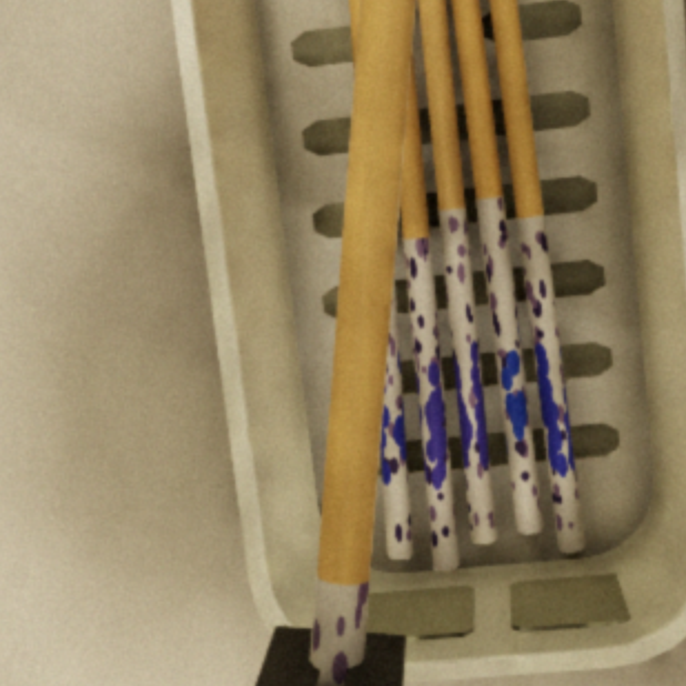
Operator: Range to the chopstick at 567,489 (mm)?
Robot: 292 millimetres
Operator: Range to the spot at 123,507 (mm)?
Robot: 317 millimetres
Operator: Range to the spot at 658,349 (mm)?
Robot: 277 millimetres
Operator: Range to the spot at 285,620 (mm)?
Robot: 267 millimetres
Operator: Range to the spot at 676,540 (mm)?
Robot: 274 millimetres
Operator: Range to the spot at 291,123 (mm)?
Robot: 293 millimetres
Operator: Distance from camera to the spot at 238,234: does it exceed 440 millimetres? (yes/no)
Robot: no
